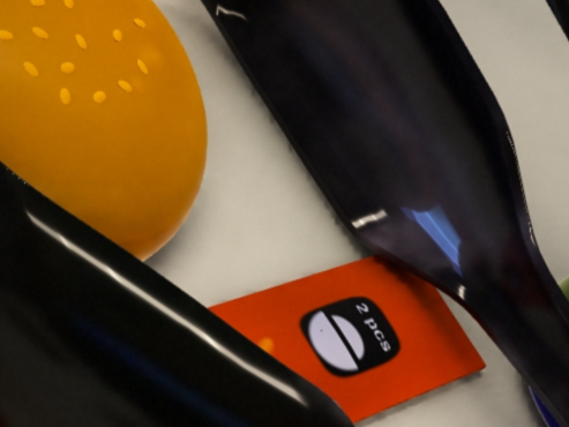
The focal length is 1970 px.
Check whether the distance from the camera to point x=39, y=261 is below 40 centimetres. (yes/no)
yes
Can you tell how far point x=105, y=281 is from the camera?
Somewhere near 25.2 centimetres.
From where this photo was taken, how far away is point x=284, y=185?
It's 37.4 centimetres away.
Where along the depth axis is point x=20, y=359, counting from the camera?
It's about 25.4 centimetres away.
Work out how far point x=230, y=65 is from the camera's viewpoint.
Estimated at 38.6 centimetres.
